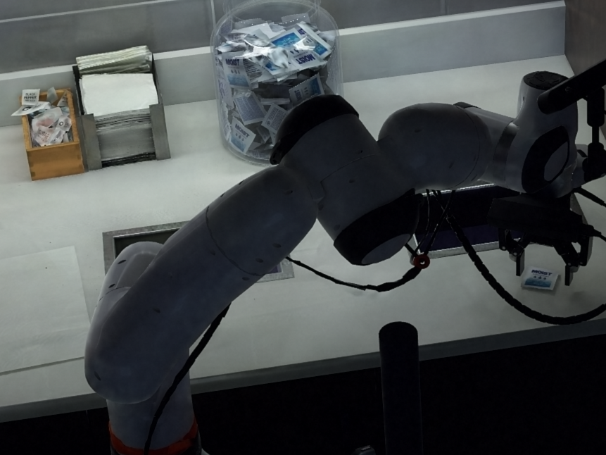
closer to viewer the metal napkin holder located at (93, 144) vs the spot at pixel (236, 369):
the spot at pixel (236, 369)
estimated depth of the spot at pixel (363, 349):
9.0 feet
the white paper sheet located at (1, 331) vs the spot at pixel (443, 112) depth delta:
1.7 feet
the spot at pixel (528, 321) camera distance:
9.1 feet
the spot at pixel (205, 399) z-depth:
9.0 feet
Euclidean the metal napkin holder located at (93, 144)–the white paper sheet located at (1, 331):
1.4 feet
